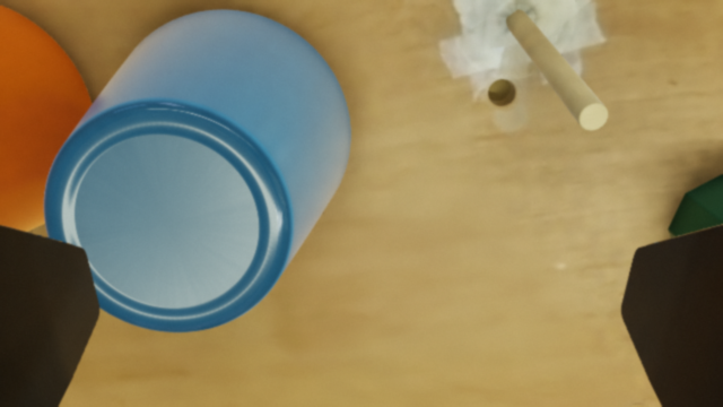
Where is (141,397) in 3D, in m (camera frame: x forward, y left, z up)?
(0.274, 0.080, -0.071)

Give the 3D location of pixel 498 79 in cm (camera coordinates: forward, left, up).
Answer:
(23.7, -4.3, 3.9)

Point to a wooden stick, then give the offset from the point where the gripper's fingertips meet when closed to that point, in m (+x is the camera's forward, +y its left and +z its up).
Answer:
(533, 34), offset (0.103, -0.047, 0.057)

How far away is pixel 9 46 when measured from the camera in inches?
8.32

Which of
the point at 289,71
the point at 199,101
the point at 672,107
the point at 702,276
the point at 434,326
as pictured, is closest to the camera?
the point at 702,276

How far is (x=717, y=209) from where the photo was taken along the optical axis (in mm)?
229

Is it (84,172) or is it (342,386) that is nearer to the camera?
(84,172)

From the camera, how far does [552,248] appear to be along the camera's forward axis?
25.5 centimetres

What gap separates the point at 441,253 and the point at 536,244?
32 mm

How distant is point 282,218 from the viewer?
0.532 feet

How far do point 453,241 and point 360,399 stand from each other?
6.9cm

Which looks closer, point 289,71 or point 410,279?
point 289,71

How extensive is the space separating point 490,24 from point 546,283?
91 mm

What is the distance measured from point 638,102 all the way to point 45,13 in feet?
0.61

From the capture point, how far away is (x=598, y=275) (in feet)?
0.85

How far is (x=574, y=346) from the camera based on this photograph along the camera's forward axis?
0.877 ft

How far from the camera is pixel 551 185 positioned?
24.8 centimetres

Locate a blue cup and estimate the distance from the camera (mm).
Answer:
(263, 154), 159 mm

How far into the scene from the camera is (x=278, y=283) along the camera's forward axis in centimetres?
25.9
